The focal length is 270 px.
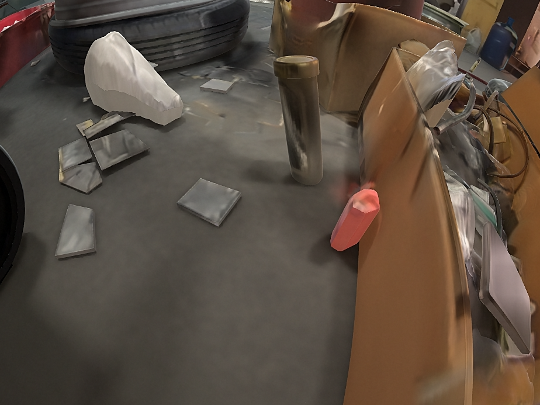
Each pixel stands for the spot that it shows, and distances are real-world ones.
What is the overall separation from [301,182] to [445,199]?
0.680 ft

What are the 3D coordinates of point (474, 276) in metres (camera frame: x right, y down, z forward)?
(0.178, 0.065, 0.183)

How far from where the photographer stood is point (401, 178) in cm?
25.0

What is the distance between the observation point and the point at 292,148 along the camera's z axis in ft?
1.075

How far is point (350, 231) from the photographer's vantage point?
266 mm

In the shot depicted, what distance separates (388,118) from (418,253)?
0.700 ft

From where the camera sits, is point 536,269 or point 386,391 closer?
point 386,391

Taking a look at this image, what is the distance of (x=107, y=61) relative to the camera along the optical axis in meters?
0.332

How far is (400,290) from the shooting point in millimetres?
193

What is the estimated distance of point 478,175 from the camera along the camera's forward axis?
0.336 m

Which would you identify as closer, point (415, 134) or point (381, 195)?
point (415, 134)

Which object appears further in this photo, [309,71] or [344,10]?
[344,10]

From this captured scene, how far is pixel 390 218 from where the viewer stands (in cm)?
25.0

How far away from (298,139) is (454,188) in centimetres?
18.6

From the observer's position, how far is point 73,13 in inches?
14.15

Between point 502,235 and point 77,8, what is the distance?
0.867 meters

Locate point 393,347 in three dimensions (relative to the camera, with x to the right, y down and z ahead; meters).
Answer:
(0.092, 0.109, 0.169)
